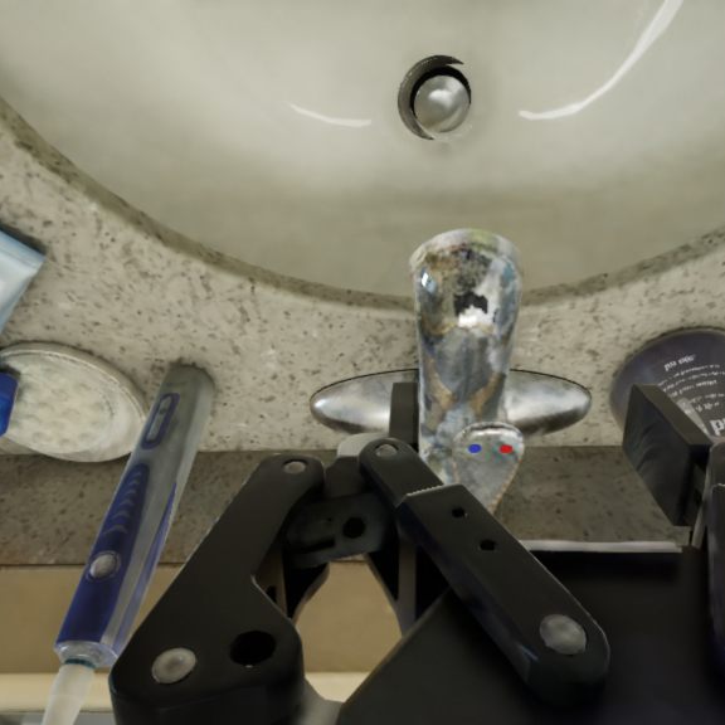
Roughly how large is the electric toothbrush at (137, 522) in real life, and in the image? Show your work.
Physical span: about 15.0 cm
Opposite edges: (84, 659), (199, 367)
Apparent span = sqrt((199 - 84)^2 + (659 - 367)^2) = 314 px
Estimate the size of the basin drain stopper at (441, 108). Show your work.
Physical span: about 3.5 cm
Opposite edges: (441, 75), (441, 133)
Apparent span = 133 - 75 = 58 px
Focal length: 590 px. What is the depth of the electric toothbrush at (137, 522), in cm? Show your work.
Depth = focal length * physical span / apparent span = 590 * 15.0 / 314 = 28.2 cm
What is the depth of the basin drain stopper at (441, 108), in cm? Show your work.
Depth = focal length * physical span / apparent span = 590 * 3.5 / 58 = 35.6 cm
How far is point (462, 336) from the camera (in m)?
0.214
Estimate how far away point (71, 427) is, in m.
0.345
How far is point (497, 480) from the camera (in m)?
0.202
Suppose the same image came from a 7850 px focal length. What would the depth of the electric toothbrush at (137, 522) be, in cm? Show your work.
Depth = focal length * physical span / apparent span = 7850 * 15.0 / 314 = 375.0 cm
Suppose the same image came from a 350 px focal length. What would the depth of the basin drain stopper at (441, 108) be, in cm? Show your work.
Depth = focal length * physical span / apparent span = 350 * 3.5 / 58 = 21.1 cm
